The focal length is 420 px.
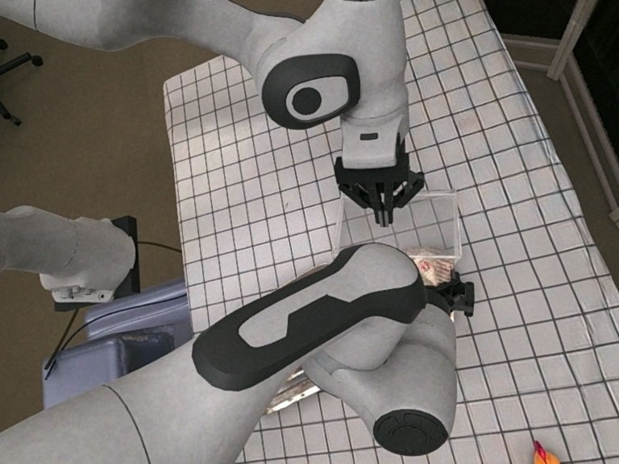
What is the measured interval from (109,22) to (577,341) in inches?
28.42

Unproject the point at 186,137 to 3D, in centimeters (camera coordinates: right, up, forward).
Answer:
(-27.9, 21.4, 92.8)

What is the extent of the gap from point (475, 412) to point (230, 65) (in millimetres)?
837

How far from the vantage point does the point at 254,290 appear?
792mm

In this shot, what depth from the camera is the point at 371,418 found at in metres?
0.413

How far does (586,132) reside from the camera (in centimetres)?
135.4

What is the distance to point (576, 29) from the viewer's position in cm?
122.9

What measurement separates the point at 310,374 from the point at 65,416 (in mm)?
257

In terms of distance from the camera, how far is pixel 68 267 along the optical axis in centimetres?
74.0

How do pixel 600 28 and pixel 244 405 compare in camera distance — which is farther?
pixel 600 28

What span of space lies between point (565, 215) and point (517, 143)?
0.465 ft

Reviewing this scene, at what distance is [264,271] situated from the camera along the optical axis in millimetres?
796

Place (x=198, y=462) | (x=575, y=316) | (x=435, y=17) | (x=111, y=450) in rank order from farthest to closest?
(x=435, y=17) → (x=575, y=316) → (x=198, y=462) → (x=111, y=450)

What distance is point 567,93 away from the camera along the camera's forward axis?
1402 mm

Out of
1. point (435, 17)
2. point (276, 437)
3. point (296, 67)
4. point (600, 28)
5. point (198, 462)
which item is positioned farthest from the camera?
point (600, 28)

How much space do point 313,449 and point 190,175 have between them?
59.3 centimetres

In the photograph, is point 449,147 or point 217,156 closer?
point 449,147

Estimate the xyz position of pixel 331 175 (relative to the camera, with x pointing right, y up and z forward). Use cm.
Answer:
(4.1, 11.0, 80.6)

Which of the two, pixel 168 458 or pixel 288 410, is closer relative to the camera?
pixel 168 458

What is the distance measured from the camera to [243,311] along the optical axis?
1.093 feet

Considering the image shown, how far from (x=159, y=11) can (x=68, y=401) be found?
1.225 feet

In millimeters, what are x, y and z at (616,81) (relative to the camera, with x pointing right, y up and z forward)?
(795, 391, 1122)

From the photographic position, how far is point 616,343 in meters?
0.618
